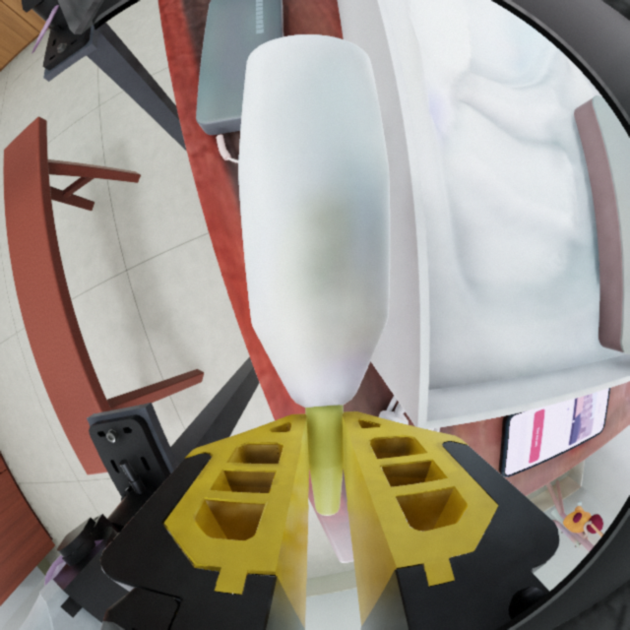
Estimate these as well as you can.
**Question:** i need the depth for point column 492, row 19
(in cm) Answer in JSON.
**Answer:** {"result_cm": 15.3}

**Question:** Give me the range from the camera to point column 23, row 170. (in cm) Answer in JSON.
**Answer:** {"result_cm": 49.0}

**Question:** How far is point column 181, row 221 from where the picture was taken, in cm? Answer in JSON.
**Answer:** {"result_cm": 98.6}

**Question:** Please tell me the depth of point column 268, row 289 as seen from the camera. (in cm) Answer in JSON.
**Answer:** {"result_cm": 7.6}

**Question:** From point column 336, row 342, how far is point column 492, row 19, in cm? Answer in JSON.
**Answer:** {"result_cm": 31.5}

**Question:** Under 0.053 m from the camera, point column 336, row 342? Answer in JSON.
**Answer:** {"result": false}

